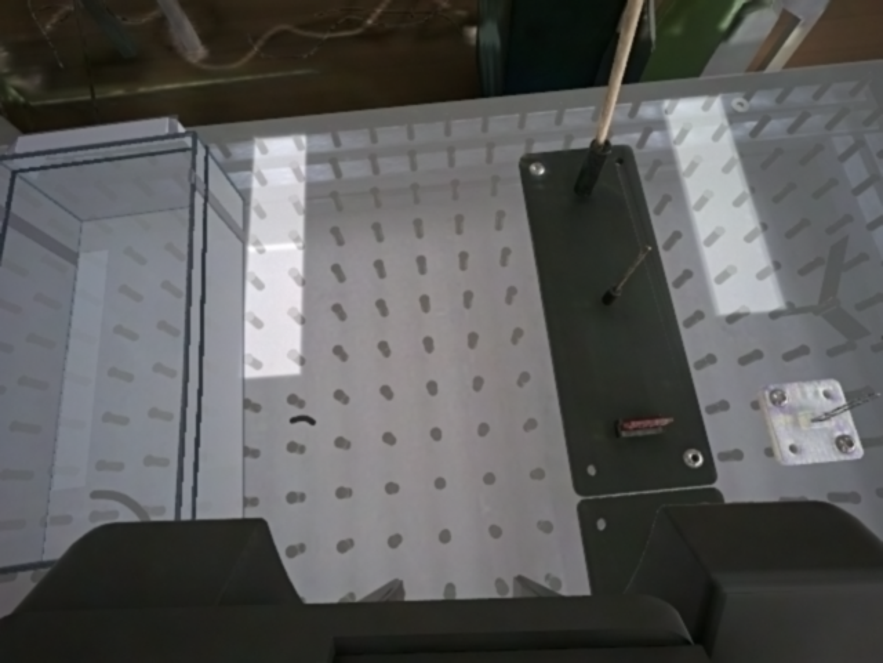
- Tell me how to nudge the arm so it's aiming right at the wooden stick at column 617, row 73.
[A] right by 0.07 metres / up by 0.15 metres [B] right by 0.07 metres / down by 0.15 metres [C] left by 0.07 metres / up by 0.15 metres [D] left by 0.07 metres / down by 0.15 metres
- [A] right by 0.07 metres / up by 0.15 metres
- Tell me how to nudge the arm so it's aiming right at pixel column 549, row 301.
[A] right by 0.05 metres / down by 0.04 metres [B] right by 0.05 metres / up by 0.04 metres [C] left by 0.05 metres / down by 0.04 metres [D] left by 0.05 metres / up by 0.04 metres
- [B] right by 0.05 metres / up by 0.04 metres
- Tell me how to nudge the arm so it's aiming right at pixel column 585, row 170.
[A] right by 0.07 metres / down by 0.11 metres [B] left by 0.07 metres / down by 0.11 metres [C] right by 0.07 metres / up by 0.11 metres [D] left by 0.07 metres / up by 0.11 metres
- [C] right by 0.07 metres / up by 0.11 metres
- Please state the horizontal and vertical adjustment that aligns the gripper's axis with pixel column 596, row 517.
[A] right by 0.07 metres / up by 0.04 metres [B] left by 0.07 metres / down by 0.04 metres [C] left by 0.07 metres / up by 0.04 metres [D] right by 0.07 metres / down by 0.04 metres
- [D] right by 0.07 metres / down by 0.04 metres
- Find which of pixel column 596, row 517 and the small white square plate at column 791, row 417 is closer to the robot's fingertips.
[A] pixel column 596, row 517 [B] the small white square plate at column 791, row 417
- [A] pixel column 596, row 517
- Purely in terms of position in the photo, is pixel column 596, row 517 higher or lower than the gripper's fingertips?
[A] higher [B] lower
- [A] higher
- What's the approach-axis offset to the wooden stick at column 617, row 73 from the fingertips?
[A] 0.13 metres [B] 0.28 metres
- [A] 0.13 metres
